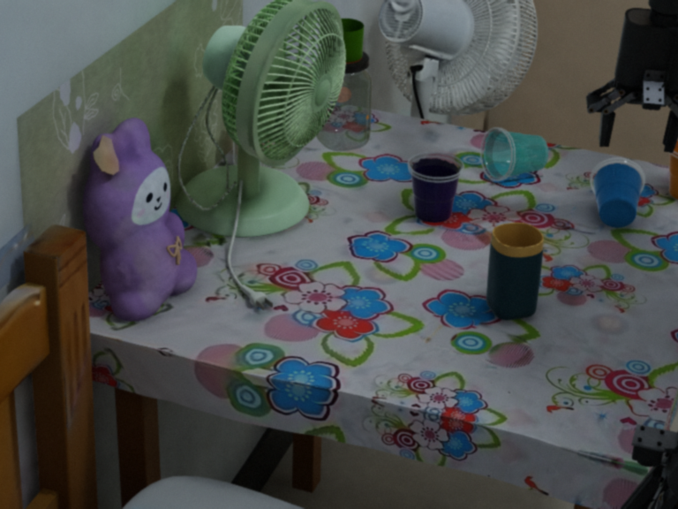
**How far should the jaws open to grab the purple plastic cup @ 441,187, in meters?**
0.06 metres.

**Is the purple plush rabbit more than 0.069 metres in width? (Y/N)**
Y.

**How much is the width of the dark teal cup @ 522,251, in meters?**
0.07 metres.

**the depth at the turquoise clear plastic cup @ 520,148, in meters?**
2.21 metres.

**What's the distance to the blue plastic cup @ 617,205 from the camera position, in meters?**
2.11 metres.

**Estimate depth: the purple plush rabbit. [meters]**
1.84 metres.

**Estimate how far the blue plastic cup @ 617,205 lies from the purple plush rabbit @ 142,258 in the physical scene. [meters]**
0.67 metres.

